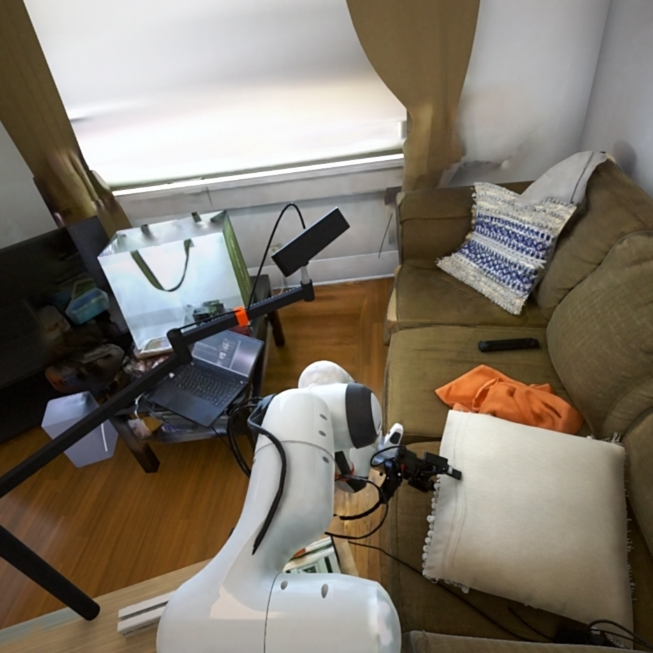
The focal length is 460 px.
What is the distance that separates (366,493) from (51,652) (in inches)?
44.96

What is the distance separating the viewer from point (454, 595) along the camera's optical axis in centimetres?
105.3

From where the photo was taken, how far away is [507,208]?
6.065 ft

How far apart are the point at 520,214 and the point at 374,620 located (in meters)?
1.701

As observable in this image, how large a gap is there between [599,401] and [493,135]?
1.584 meters

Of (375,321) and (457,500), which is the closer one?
(457,500)

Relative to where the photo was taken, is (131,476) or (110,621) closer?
(110,621)

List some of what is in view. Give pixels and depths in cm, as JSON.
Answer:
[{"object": "white pillow", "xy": [540, 523], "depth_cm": 100.0}, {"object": "laptop", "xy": [199, 398], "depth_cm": 164.2}, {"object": "black remote", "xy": [496, 347], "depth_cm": 165.6}, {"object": "light grey cloth", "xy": [559, 178], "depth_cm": 171.3}, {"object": "woven pillow", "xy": [513, 243], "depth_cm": 182.8}]

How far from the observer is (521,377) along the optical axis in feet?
5.100

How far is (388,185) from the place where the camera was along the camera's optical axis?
2475 millimetres

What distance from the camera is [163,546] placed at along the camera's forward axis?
67.65 inches

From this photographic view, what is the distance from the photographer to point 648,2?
5.540 feet

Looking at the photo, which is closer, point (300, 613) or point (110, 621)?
point (300, 613)

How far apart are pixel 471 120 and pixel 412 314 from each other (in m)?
1.130

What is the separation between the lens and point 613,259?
1434 mm

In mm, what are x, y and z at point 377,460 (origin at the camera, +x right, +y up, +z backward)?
(128, -339, -1155)

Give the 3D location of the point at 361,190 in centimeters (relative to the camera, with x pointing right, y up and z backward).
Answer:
(18.9, 73.9, -249.4)

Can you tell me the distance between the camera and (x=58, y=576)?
2.603ft
